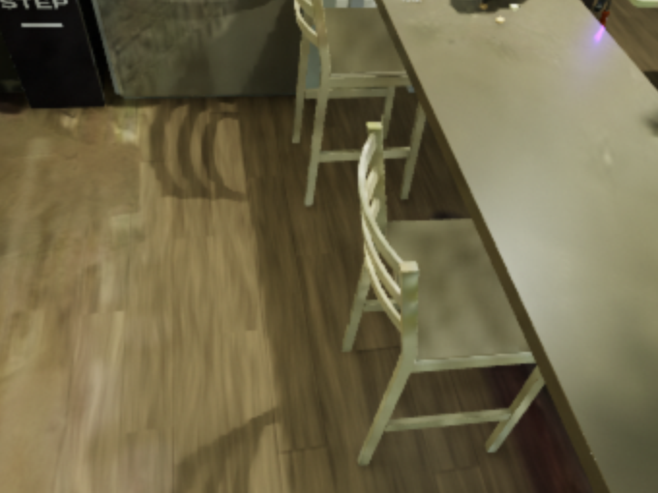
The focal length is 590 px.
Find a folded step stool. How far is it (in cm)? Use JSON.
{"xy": [39, 12], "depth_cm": 231.2}
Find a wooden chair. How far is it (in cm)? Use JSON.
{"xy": [428, 289], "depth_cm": 144.7}
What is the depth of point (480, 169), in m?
1.295
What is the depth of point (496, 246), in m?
1.156
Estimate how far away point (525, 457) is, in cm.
186.7
